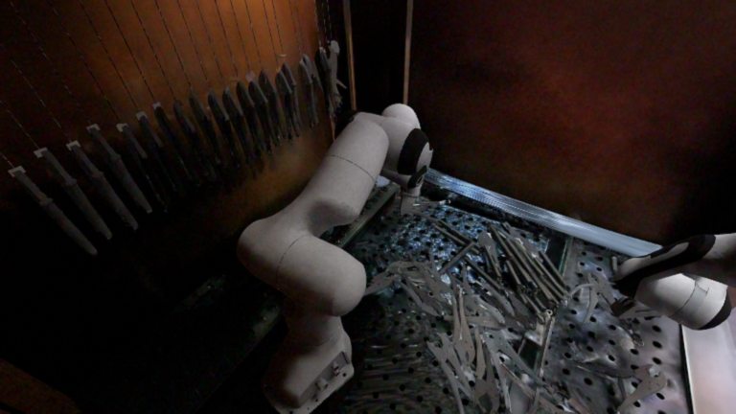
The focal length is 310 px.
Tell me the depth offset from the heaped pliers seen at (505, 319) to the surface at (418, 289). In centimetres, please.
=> Depth difference is 13.6 cm.
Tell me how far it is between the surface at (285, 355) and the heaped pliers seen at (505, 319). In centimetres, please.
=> Looks like 62.1 cm.
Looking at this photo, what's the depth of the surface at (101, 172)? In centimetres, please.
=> About 61.3 cm.
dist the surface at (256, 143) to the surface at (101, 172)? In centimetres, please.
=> I'd say 41.3 cm.
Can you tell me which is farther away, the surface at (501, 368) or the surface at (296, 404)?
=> The surface at (501, 368), by depth.
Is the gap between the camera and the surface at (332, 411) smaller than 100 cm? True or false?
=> True.
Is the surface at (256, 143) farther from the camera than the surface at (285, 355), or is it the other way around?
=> The surface at (256, 143) is the more distant one.
